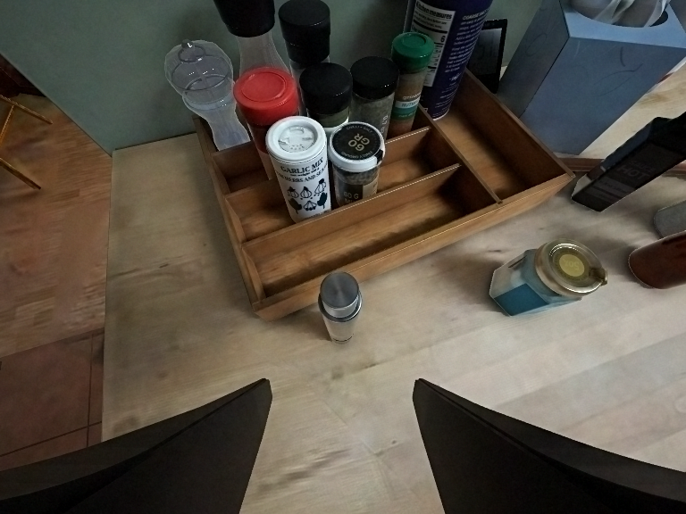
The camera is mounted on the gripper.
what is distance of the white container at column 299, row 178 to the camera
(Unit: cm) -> 22.9
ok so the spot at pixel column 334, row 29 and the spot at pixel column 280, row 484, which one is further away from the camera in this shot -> spot at pixel column 334, row 29
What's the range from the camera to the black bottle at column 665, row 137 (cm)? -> 24.3
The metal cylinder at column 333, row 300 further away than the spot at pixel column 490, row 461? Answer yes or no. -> yes
